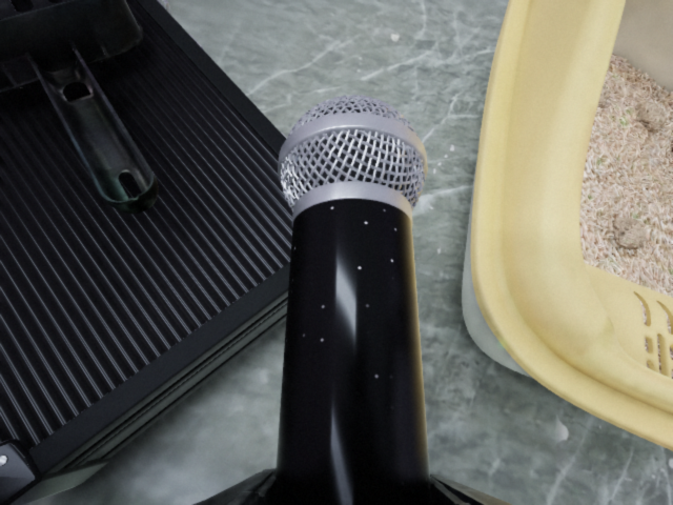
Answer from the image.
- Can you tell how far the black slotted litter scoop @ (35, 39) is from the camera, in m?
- 0.194 m.
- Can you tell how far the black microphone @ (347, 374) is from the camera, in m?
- 0.087 m.
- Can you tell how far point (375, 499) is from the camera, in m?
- 0.078 m.
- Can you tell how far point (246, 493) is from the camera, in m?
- 0.066 m.
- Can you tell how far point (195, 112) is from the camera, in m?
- 0.225 m.
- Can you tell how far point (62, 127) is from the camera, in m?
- 0.209 m.
